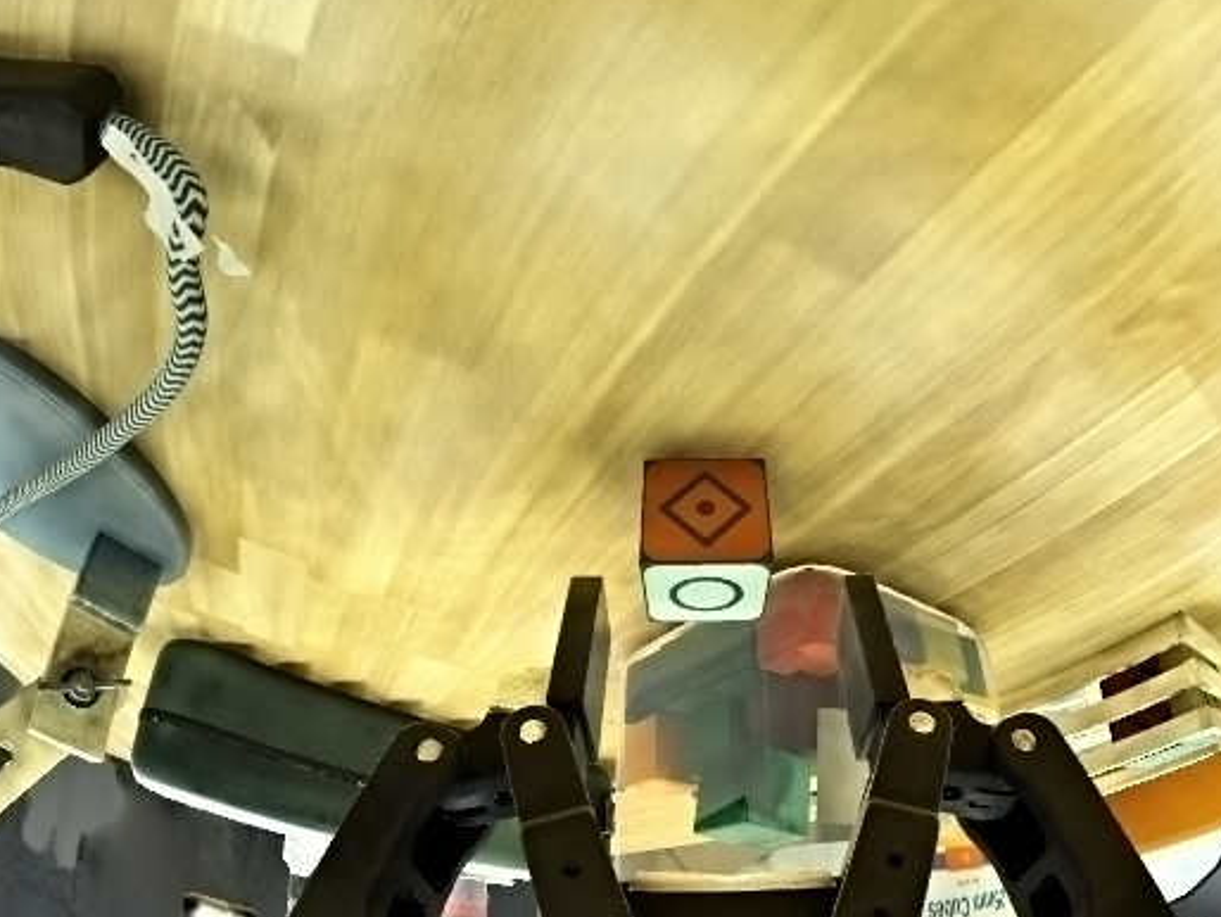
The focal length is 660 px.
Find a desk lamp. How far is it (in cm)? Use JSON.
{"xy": [124, 547], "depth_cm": 17.2}
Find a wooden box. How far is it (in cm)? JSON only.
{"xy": [1184, 685], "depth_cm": 23.3}
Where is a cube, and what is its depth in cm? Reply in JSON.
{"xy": [697, 545], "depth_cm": 14.3}
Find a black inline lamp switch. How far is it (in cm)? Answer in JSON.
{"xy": [53, 143], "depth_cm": 6.0}
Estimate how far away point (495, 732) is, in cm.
11.1
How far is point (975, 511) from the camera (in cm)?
17.9
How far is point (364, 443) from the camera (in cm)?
15.0
